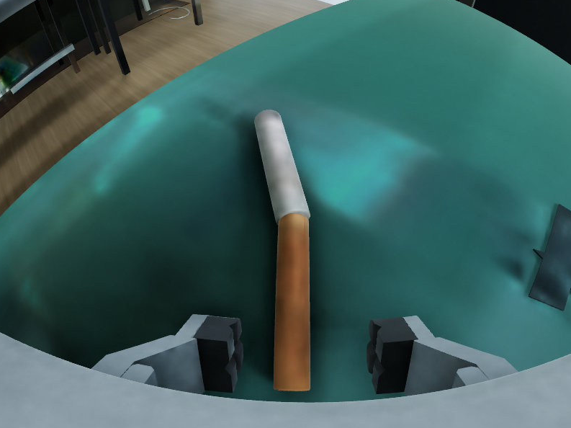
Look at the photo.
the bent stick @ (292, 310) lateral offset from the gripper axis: Left by 0.4 cm.
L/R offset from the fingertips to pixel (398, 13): Right by 10.2 cm.
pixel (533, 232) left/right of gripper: Right.
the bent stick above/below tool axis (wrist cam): Up by 0.7 cm.
